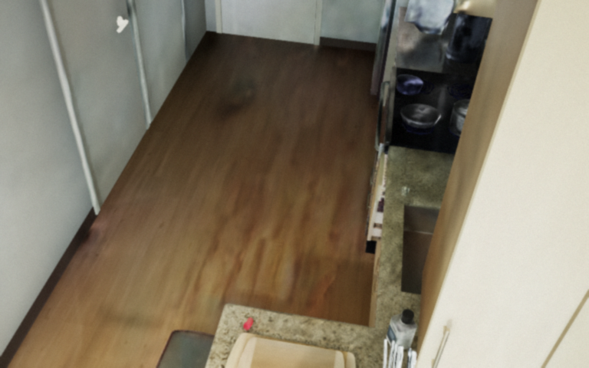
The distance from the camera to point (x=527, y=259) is one hundred nine centimetres.
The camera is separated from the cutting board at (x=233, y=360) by two hundred three centimetres.
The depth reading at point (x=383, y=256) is two hundred forty-three centimetres.
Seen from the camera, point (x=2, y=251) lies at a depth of two hundred seventy-six centimetres.
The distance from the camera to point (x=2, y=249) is two hundred seventy-five centimetres.
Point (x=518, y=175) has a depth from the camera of ninety-seven centimetres.
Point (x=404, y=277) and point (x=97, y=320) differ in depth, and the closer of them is point (x=404, y=277).
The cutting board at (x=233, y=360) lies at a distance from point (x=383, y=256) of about seventy-eight centimetres.
